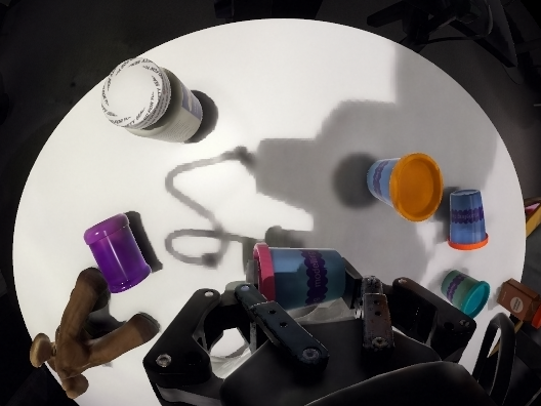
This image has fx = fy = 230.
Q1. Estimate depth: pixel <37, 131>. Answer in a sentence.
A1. The depth is 771 millimeters.

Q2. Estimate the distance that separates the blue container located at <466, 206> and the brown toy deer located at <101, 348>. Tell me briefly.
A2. Around 391 millimeters, point to point.

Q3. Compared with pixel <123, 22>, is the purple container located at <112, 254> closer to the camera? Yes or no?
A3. yes

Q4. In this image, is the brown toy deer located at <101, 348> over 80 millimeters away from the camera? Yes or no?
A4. yes

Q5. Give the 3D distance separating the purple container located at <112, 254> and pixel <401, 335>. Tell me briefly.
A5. Best guess: 198 millimeters.

